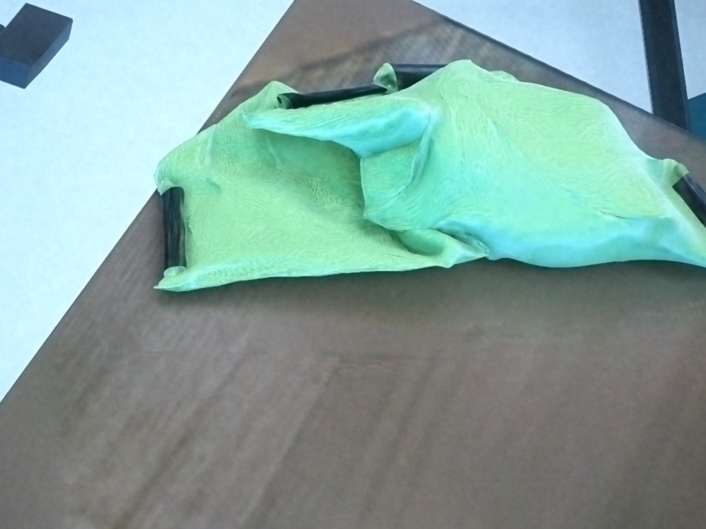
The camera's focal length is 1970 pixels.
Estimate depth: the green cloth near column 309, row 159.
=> 894 millimetres
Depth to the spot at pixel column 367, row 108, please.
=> 855 millimetres
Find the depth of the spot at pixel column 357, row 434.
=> 795 millimetres
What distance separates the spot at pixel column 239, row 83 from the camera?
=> 927 millimetres
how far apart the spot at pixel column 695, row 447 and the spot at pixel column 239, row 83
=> 271 millimetres
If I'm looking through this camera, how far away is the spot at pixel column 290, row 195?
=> 872 millimetres
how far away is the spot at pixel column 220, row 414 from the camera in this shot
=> 782 millimetres
